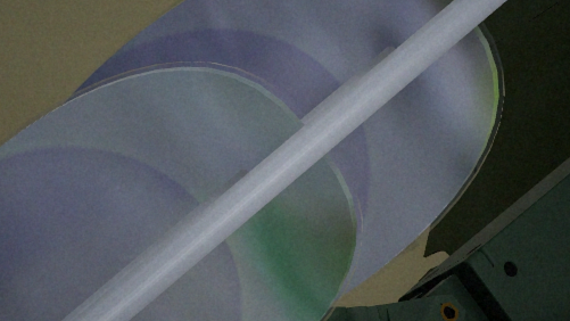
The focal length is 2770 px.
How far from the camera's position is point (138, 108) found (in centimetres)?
38.1

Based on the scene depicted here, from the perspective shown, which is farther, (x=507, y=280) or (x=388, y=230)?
(x=507, y=280)

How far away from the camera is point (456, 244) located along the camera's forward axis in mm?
1680

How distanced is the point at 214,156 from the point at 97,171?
0.132ft

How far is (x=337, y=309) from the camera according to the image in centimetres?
75.1

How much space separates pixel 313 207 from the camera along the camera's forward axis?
1.175 ft

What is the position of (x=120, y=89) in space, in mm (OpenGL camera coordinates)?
(-23, 10, -381)

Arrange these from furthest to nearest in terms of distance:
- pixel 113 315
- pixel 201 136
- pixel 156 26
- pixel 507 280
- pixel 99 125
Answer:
pixel 507 280
pixel 156 26
pixel 99 125
pixel 201 136
pixel 113 315

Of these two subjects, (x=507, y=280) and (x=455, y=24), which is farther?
(x=507, y=280)

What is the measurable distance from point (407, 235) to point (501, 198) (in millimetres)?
1221

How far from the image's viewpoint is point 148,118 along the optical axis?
0.38 meters

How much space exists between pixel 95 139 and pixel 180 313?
0.113 feet

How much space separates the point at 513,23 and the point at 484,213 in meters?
0.13

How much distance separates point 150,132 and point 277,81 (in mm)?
36

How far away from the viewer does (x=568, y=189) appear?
0.80 metres

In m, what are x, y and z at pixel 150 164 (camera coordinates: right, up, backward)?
(-0.019, -0.001, -0.390)

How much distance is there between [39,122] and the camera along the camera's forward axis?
1.353ft

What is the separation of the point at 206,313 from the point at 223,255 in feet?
0.07

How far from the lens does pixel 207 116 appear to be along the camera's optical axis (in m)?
0.36

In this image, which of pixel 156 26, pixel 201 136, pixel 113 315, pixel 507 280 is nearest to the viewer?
pixel 113 315

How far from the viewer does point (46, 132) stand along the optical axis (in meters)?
0.41

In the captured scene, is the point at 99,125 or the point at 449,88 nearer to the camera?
the point at 449,88

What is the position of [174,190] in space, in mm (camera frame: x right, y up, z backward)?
(-16, -4, -390)
